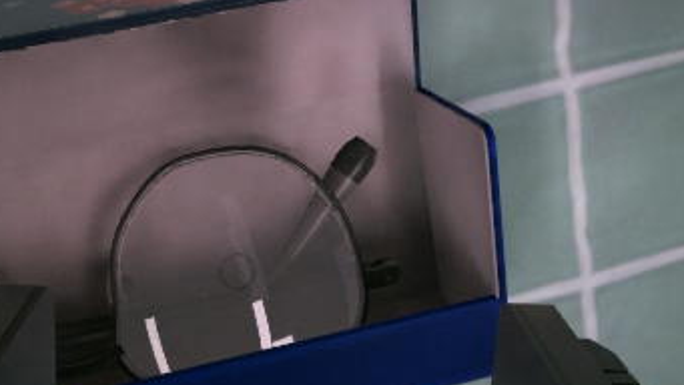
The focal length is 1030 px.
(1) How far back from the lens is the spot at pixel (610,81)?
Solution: The z-distance from the camera to the spot at pixel (610,81) is 22.9cm.
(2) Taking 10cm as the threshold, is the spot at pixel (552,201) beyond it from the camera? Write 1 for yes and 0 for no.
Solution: 1
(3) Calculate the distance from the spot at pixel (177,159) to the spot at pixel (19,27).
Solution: The spot at pixel (19,27) lies at a distance from the spot at pixel (177,159) of about 6.4cm.
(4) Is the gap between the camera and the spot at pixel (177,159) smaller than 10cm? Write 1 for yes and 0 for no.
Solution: 0
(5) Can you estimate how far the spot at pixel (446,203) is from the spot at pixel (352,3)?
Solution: Measured point to point, the spot at pixel (352,3) and the spot at pixel (446,203) are 4.5cm apart.
